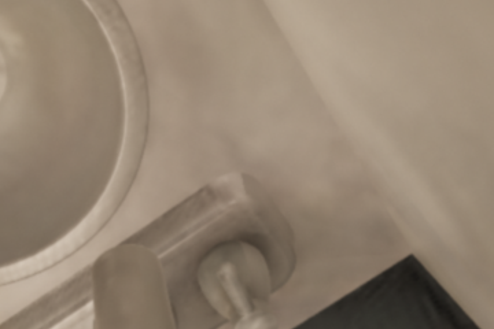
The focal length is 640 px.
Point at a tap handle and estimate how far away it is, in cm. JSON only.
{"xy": [224, 281], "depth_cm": 22.6}
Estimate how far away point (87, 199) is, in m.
0.275
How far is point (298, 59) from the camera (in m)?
0.257
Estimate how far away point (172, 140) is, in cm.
26.4
